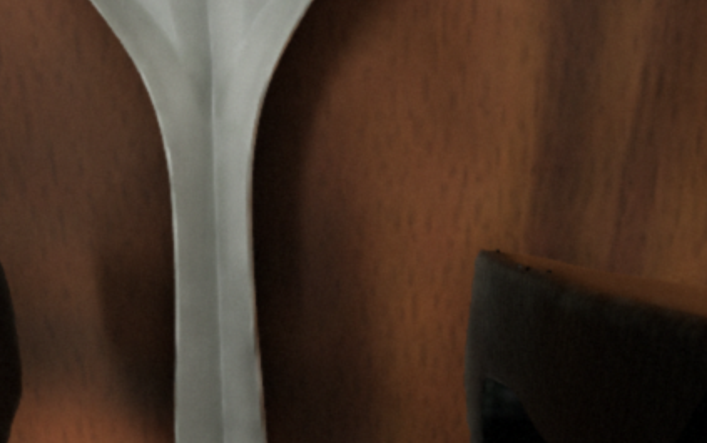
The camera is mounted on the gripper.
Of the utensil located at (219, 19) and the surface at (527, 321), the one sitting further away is the utensil located at (219, 19).
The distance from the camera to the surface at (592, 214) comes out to 11 centimeters.
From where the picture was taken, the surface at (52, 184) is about 10 centimeters away.
